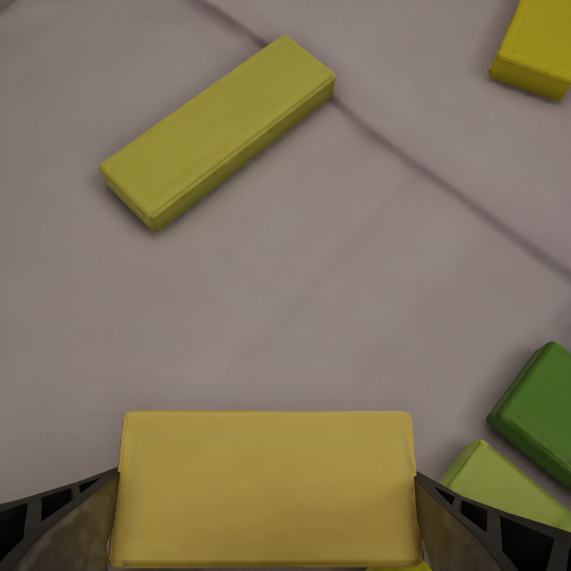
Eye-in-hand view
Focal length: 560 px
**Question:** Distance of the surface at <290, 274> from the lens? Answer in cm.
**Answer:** 19 centimeters.

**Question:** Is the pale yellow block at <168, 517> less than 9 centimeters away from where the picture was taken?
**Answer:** Nope.

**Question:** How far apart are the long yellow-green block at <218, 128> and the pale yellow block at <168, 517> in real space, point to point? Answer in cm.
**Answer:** 14 centimeters.

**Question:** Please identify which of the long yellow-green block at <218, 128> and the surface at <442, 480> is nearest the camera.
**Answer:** The surface at <442, 480>.

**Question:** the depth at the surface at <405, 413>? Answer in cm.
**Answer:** 12 centimeters.

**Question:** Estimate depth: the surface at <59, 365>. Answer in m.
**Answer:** 0.18 meters.

